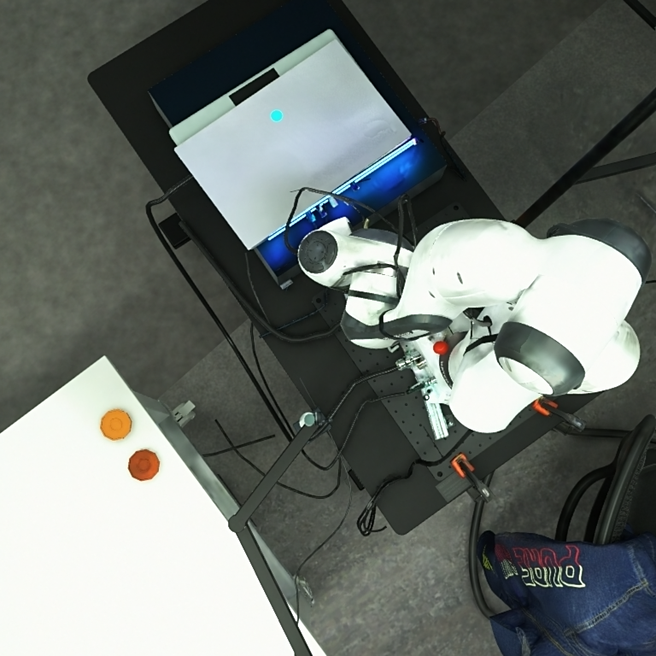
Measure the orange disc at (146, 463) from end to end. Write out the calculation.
Real size ~ 6.2 cm
Opposite edges: (129, 472), (157, 458)
Apparent size = sqrt((157 - 129)**2 + (472 - 458)**2) = 31 px
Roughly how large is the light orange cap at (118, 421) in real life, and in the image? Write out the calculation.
Real size ~ 6.4 cm
Opposite edges: (104, 436), (127, 413)
Apparent size = sqrt((127 - 104)**2 + (436 - 413)**2) = 33 px
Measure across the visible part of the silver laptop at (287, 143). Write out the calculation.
Real size ~ 39.8 cm
Opposite edges: (207, 194), (375, 88)
Apparent size = sqrt((375 - 207)**2 + (194 - 88)**2) = 199 px
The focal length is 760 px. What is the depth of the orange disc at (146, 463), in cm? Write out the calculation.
Distance = focal length * real size / apparent size = 760 * 6.2 / 31 = 152.0 cm
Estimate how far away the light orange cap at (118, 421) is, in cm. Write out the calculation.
Distance = focal length * real size / apparent size = 760 * 6.4 / 33 = 147.4 cm
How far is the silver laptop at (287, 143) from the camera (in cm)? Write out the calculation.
Distance = focal length * real size / apparent size = 760 * 39.8 / 199 = 152.0 cm
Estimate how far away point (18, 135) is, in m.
2.413
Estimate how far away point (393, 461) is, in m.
1.540
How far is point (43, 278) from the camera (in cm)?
234.4
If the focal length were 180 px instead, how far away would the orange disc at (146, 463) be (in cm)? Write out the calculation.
Distance = focal length * real size / apparent size = 180 * 6.2 / 31 = 36.0 cm
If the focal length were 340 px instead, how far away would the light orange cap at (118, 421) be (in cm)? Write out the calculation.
Distance = focal length * real size / apparent size = 340 * 6.4 / 33 = 65.9 cm
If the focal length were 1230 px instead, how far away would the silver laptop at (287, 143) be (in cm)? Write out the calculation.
Distance = focal length * real size / apparent size = 1230 * 39.8 / 199 = 246.0 cm
